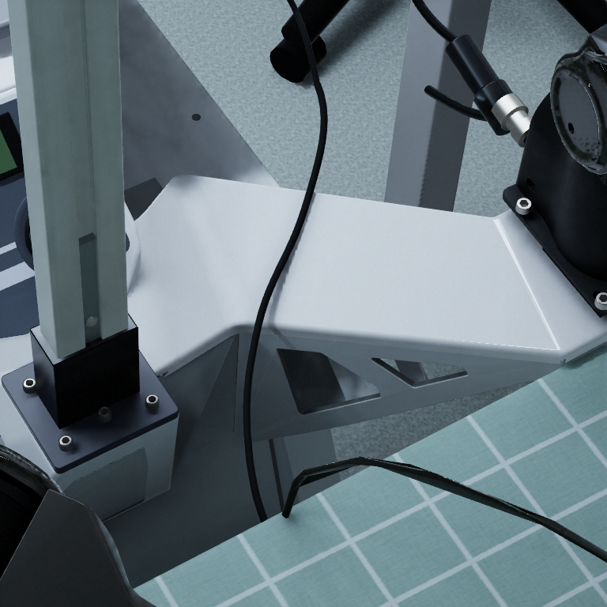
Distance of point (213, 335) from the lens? Point (213, 335) sits about 1.05 m away.
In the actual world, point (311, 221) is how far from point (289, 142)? Best guess: 0.99 m.
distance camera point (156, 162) Close to 1.15 m.
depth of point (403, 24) Around 2.18 m.
